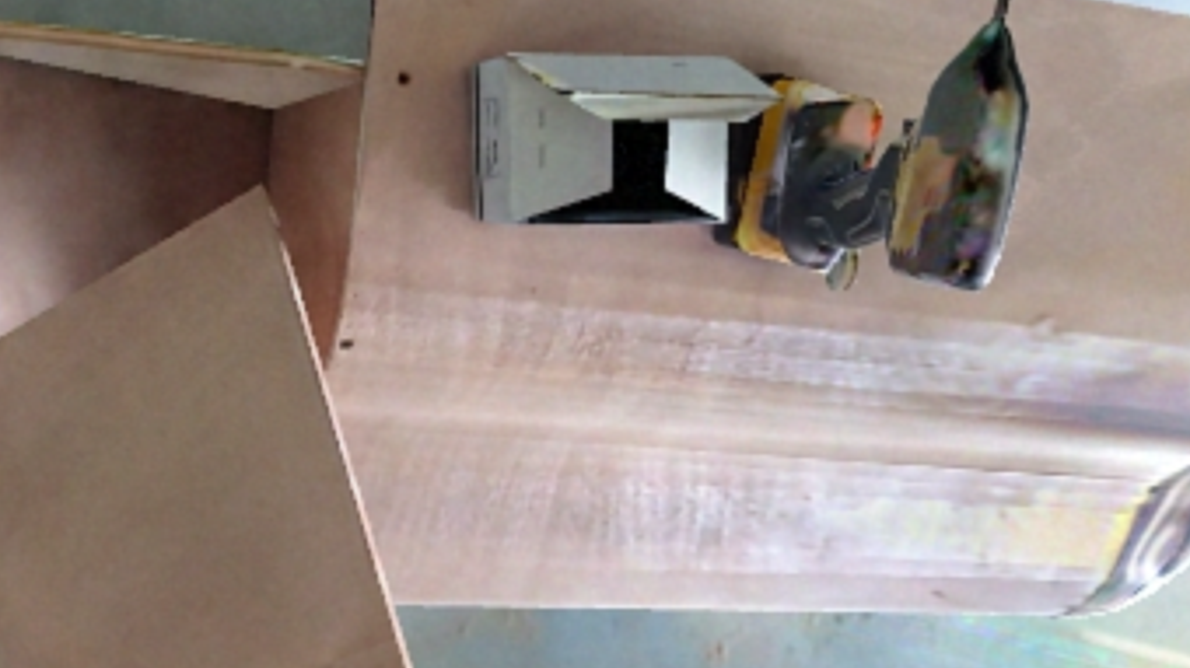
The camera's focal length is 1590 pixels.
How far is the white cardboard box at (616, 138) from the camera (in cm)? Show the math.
Actual size ≈ 14.8 cm
Edges: (472, 138), (728, 138)
Apparent size = 728 - 472 = 256 px
Distance from the camera = focal length · actual size / apparent size = 1590 · 14.8 / 256 = 91.9 cm
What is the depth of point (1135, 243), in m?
1.109
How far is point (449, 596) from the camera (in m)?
1.248
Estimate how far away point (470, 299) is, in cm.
95.8
